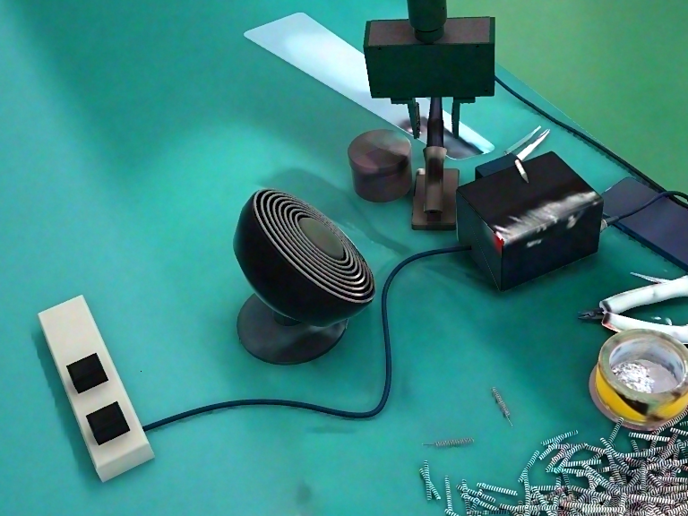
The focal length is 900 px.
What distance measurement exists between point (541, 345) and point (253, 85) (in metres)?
0.69

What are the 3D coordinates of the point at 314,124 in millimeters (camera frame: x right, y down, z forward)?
(-44, -204, 1375)

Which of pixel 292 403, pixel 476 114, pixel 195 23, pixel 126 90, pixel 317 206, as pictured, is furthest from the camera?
pixel 195 23

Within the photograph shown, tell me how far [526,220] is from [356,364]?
0.26 meters

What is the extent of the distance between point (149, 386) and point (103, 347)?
7.4 cm

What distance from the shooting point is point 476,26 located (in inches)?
40.59

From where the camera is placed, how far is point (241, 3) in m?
1.67

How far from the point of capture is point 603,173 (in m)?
1.23

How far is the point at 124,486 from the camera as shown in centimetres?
95.5

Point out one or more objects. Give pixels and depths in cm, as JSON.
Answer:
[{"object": "black desk fan", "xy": [292, 311], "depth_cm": 99.0}, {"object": "yellow cylinder", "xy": [646, 399], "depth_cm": 90.7}, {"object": "black soldering station", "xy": [504, 227], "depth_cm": 103.5}, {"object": "dark soldering iron", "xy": [433, 139], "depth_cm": 117.6}, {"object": "dark cord", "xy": [513, 93], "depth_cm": 134.4}, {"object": "power strip", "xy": [110, 409], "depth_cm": 96.3}]

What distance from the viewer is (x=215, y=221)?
124.0 cm

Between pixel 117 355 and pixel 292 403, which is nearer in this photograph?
pixel 292 403

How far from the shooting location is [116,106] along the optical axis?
57.81 inches

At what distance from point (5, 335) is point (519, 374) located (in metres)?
0.63

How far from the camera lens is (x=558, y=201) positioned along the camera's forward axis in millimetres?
1056

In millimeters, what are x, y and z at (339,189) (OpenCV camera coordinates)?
(-7, -96, 1260)

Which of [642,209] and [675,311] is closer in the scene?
[675,311]

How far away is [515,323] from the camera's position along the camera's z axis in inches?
41.52
